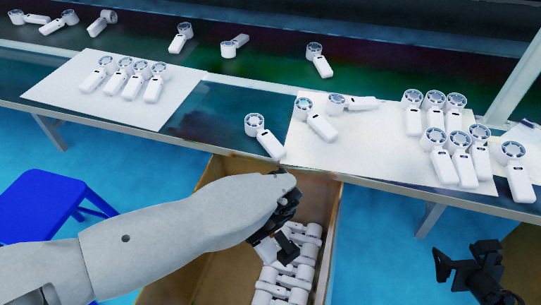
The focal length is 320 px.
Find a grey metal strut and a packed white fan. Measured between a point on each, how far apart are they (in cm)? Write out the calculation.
Grey metal strut: pixel (517, 88), depth ≈ 86.6 cm
Packed white fan: pixel (299, 296), depth ≈ 98.1 cm
Gap across the image ≈ 84.0 cm
Depth gap = 98.1 - 86.6 = 11.5 cm
Distance = sqrt(gap across the image^2 + depth gap^2) = sqrt(84.0^2 + 11.5^2) = 84.8 cm
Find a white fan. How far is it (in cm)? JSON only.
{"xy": [141, 75], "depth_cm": 112.5}
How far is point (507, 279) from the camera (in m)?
1.16
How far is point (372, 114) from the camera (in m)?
1.01
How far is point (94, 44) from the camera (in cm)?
134.4
